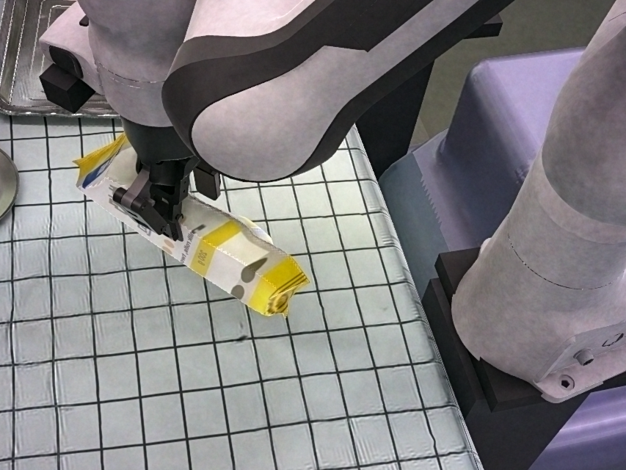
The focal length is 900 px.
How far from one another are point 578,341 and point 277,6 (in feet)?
1.561

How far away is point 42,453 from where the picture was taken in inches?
30.58

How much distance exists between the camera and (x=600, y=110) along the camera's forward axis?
21.37 inches

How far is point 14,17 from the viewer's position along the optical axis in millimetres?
1060

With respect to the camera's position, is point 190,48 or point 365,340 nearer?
point 190,48

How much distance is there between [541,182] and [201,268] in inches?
11.82

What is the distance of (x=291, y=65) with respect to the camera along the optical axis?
43.9cm

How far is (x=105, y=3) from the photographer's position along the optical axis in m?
0.523

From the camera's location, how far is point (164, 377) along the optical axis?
831 millimetres

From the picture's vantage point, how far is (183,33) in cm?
55.3

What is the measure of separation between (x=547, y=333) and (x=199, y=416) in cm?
32.1

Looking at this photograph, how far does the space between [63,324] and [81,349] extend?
32mm

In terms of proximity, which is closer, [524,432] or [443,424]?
[443,424]

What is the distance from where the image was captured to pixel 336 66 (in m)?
0.437

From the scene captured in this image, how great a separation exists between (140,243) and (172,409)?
0.186m

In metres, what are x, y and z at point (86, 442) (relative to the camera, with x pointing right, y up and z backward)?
(-0.198, -0.181, -0.787)

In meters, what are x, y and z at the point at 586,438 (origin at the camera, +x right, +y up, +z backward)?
(0.374, -0.278, -1.222)

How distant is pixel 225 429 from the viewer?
31.84 inches

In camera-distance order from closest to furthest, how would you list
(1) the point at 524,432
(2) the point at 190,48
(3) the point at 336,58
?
(3) the point at 336,58, (2) the point at 190,48, (1) the point at 524,432

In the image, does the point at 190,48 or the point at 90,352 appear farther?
the point at 90,352

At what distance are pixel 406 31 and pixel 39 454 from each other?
1.753 feet

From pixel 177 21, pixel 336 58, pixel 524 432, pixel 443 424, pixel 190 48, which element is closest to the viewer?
pixel 336 58

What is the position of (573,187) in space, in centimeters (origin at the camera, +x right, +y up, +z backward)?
(16.6, 3.0, -56.9)
